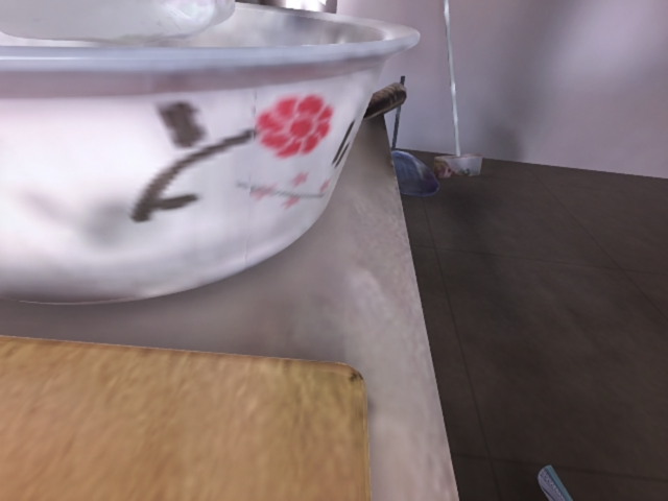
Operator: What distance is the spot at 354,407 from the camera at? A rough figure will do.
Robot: About 6 cm from the camera.
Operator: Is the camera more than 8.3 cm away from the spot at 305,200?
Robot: Yes.
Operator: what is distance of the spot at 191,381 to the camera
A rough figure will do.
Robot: The camera is 6 cm from the spot at 191,381.
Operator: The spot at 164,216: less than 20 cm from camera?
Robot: Yes.
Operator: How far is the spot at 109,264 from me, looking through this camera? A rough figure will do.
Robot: Approximately 8 cm.
